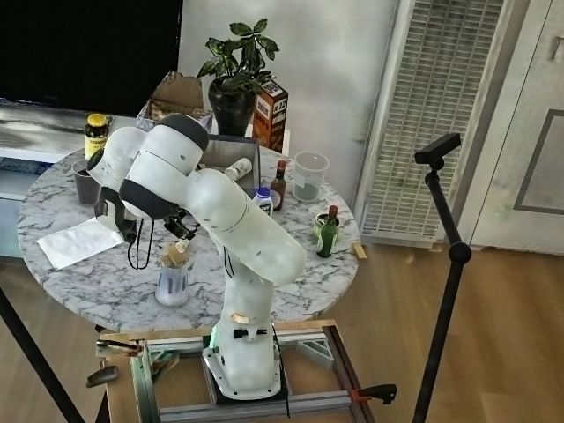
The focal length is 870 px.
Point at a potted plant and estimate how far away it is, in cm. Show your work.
Position in the image: (236, 118)
Edge pixels: (200, 70), (271, 80)
Size in pixels = √((271 - 200)² + (80 - 70)²) = 72 px
Real size ≈ 26.1 cm
Depth = focal length · real size / size in pixels = 870 · 26.1 / 72 = 315.4 cm
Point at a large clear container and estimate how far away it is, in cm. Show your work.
Position in the image: (314, 176)
Edge pixels: (298, 199), (315, 151)
Size in pixels = √((315 - 298)² + (199 - 151)²) = 51 px
Real size ≈ 16.8 cm
Depth = focal length · real size / size in pixels = 870 · 16.8 / 51 = 286.6 cm
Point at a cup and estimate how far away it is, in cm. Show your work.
Position in the image: (175, 295)
Edge pixels: (157, 285), (187, 283)
Size in pixels = √((187 - 157)² + (285 - 283)²) = 30 px
Real size ≈ 8.0 cm
Depth = focal length · real size / size in pixels = 870 · 8.0 / 30 = 232.0 cm
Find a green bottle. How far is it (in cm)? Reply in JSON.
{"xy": [322, 251], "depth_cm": 260.8}
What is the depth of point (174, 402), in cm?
202.6
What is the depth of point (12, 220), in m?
3.299
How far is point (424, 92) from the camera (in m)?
3.398
